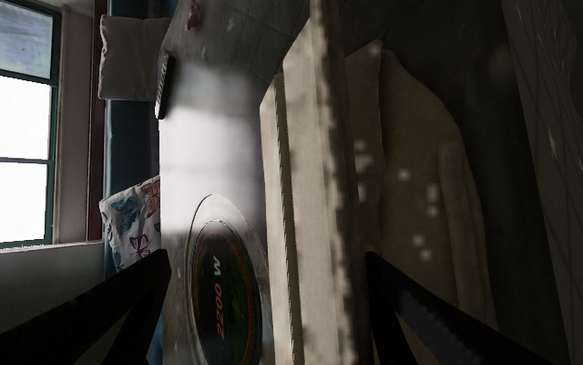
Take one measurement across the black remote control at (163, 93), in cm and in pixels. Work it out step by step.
Actual size: about 15.4 cm
Opposite edges: (159, 119), (171, 52)
Size in the image = sqrt((171 - 159)^2 + (119 - 52)^2) = 68 px
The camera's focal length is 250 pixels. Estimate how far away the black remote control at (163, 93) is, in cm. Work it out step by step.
Distance from the camera = focal length * actual size / size in the image = 250 * 15.4 / 68 = 56.6 cm
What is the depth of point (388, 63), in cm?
15.2
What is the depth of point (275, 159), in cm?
19.0
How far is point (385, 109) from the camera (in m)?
0.154
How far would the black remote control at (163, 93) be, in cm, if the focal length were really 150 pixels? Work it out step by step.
Distance from the camera = focal length * actual size / size in the image = 150 * 15.4 / 68 = 34.0 cm
